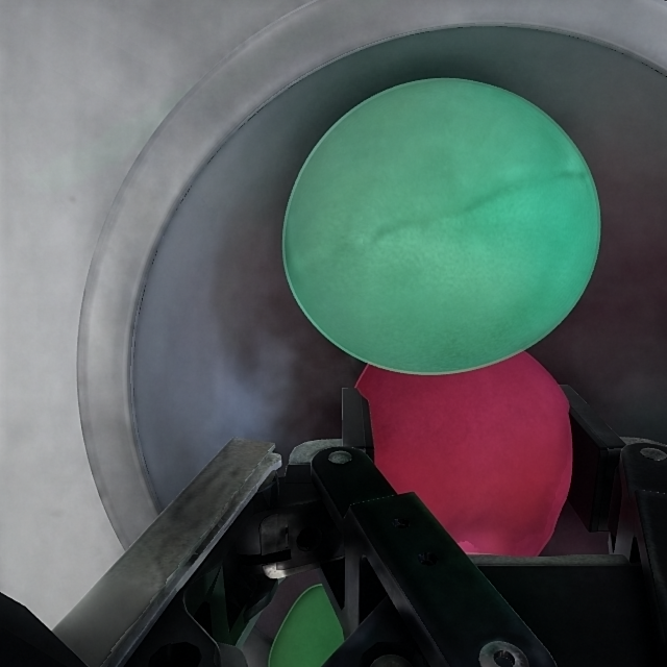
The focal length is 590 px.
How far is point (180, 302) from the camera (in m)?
0.14
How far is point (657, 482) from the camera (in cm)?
11.1
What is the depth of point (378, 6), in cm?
11.1
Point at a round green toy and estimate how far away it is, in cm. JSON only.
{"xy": [406, 276], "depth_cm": 10.9}
